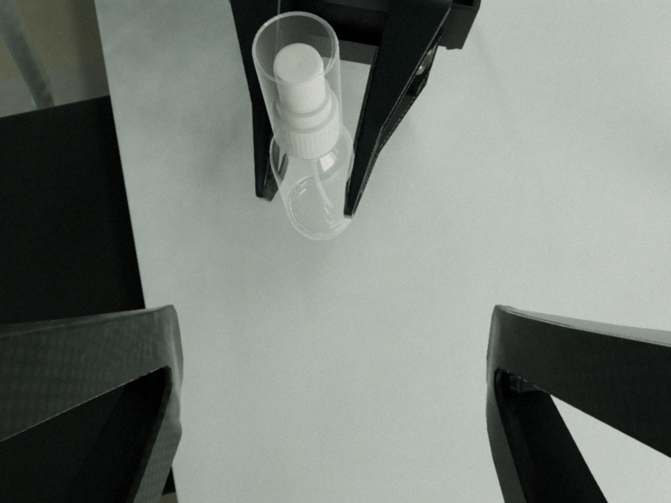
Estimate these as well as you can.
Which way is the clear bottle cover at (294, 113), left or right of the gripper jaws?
Left
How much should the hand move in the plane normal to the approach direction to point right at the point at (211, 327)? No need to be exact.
3 inches left, then 3 inches down
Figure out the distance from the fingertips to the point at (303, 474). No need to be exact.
7 inches
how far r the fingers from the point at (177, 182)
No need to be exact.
8 inches
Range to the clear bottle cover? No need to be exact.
5 inches
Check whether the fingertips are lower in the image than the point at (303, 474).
No
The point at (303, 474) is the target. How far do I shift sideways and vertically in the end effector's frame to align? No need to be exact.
1 inch left, then 5 inches down
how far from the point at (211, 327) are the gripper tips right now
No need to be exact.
7 inches
